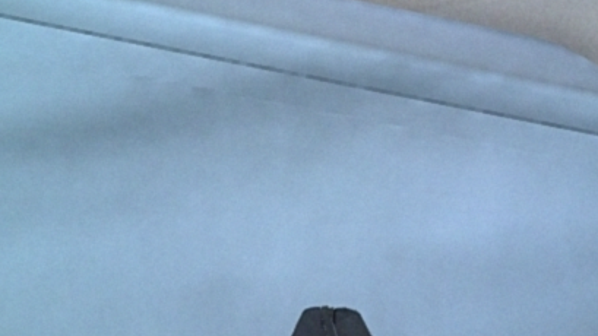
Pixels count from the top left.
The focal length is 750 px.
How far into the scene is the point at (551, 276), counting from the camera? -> 13.6 centimetres
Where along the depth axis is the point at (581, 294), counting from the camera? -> 13.7 centimetres
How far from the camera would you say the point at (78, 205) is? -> 13.3 centimetres
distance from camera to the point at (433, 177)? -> 13.1 centimetres
